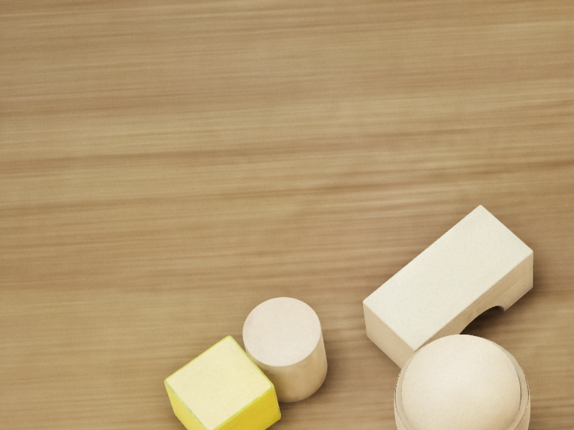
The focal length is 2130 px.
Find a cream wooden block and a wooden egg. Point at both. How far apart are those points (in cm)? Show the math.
Cream wooden block: at (436, 300), depth ≈ 79.9 cm
Wooden egg: at (460, 382), depth ≈ 72.8 cm
Difference in the image plane ≈ 3.0 cm
Depth difference = 79.9 - 72.8 = 7.1 cm
Distance = √(difference in the image plane² + depth difference²) = √(3.0² + 7.1²) = 7.7 cm
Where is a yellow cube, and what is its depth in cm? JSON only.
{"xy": [228, 377], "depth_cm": 78.8}
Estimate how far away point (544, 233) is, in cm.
84.5
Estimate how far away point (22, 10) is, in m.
0.904
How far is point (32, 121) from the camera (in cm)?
87.7
